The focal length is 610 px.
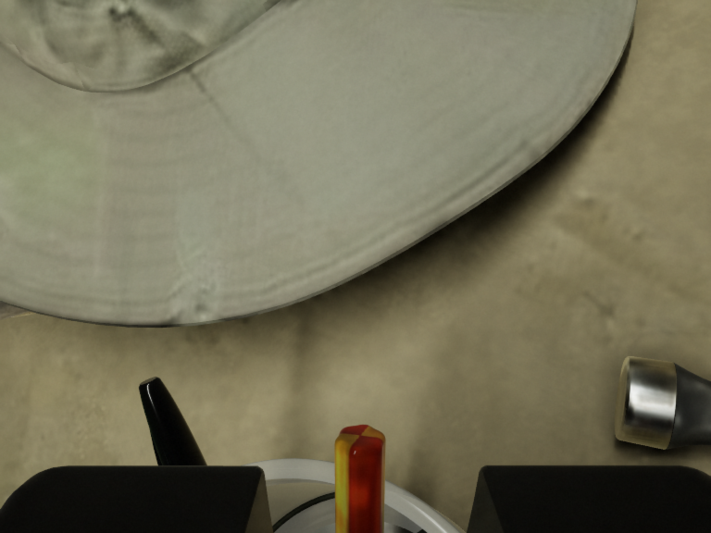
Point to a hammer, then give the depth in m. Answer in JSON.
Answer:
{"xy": [658, 394], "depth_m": 0.163}

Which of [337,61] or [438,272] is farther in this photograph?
[438,272]

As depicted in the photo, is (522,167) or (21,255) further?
(21,255)

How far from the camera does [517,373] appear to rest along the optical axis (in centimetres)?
20.0

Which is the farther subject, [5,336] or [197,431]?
[5,336]

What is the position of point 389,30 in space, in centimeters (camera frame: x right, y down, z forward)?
(1.1, -7.7, 19.9)

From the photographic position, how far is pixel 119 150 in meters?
0.211

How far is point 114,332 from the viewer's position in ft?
0.838

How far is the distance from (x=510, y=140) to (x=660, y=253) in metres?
0.063

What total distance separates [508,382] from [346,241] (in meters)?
0.073

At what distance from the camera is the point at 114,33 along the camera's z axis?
8.41 inches

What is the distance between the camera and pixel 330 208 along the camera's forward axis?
0.597 ft

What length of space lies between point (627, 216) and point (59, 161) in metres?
0.198

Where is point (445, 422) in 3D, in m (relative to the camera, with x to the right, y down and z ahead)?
(0.030, 0.052, 0.203)

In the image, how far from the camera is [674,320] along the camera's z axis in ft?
0.626

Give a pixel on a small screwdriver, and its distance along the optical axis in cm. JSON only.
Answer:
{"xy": [359, 498], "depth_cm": 12.8}

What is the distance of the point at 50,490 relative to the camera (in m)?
0.047

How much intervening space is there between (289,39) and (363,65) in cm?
2.8

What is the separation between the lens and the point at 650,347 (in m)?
0.190
